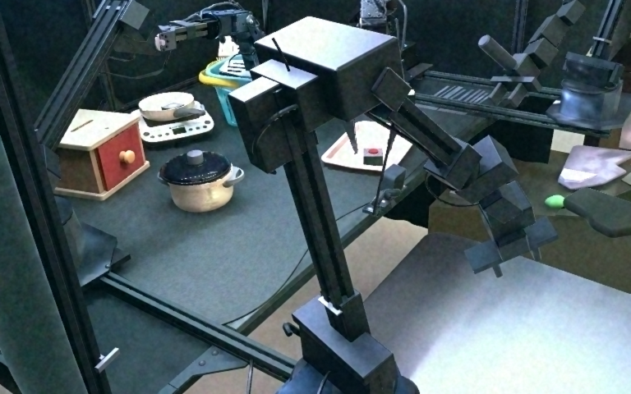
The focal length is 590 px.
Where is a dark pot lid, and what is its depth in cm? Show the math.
Position in the image: (200, 171)
Edges: (161, 167), (230, 167)
Span in the image = 230 - 161 = 69 px
Real span ≈ 11.8 cm
Distance = focal length * real span / span in the image = 590 * 11.8 / 69 = 100.9 cm
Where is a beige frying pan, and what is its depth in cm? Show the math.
Position in the image: (154, 103)
Edges: (139, 110), (194, 103)
Span in the image = sqrt((194 - 139)^2 + (110 - 103)^2) = 55 px
Real span ≈ 11.6 cm
Distance = focal length * real span / span in the image = 590 * 11.6 / 55 = 124.4 cm
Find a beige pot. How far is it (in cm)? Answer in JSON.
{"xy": [220, 196], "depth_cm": 98.8}
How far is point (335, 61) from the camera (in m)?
0.359
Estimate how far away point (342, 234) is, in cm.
91.7
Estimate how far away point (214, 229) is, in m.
0.945
